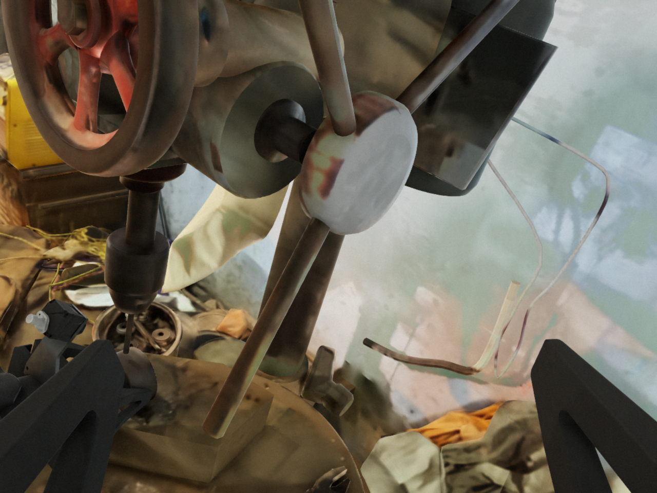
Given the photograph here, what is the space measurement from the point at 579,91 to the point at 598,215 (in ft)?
0.836

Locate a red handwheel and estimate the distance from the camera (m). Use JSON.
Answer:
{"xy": [164, 54], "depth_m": 0.185}

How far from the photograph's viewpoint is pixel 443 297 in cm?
108.1

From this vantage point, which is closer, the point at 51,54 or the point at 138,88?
the point at 138,88

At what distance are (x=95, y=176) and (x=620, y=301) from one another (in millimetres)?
1494

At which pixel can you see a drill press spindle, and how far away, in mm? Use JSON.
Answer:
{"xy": [143, 280], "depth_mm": 427}

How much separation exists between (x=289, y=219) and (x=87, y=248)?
1070 mm

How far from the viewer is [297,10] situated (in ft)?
1.221

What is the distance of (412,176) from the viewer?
2.093 ft

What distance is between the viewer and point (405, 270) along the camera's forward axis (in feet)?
3.703

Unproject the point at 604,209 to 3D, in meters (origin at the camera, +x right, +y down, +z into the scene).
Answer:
(0.475, -0.063, 0.839)

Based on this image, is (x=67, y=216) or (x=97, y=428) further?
(x=67, y=216)

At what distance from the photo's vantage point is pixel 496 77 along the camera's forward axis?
1.738 feet

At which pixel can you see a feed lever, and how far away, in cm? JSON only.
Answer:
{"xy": [344, 153], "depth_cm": 28.7}

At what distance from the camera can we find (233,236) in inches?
29.32

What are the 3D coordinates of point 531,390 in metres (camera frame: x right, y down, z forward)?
(0.414, 0.293, 0.995)

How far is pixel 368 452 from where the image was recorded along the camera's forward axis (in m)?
1.327

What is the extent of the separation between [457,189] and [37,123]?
1.691 feet

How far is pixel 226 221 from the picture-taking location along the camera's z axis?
72.8 cm

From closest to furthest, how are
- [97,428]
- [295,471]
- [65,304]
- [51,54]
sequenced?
[97,428]
[51,54]
[65,304]
[295,471]
